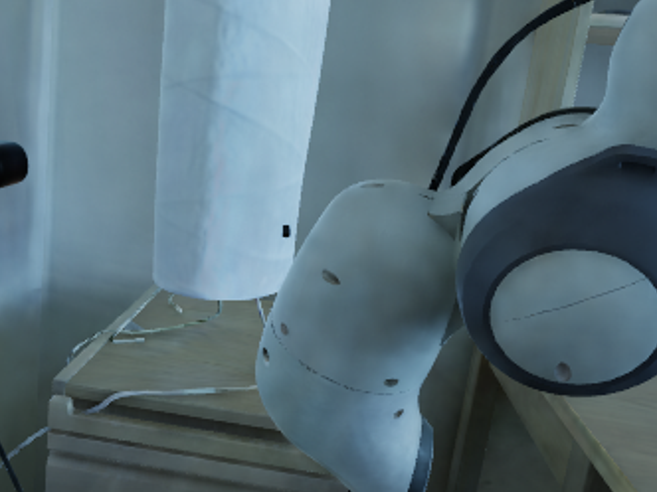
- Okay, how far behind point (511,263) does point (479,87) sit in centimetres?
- 11.1 centimetres
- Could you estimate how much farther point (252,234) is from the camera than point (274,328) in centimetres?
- 50.5 centimetres
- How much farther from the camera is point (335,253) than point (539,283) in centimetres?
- 9.4 centimetres
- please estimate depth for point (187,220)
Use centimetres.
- 96.1 centimetres
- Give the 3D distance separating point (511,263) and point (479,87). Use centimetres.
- 14.9 centimetres
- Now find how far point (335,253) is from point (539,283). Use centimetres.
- 12.8 centimetres
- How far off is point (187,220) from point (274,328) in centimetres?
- 51.3 centimetres
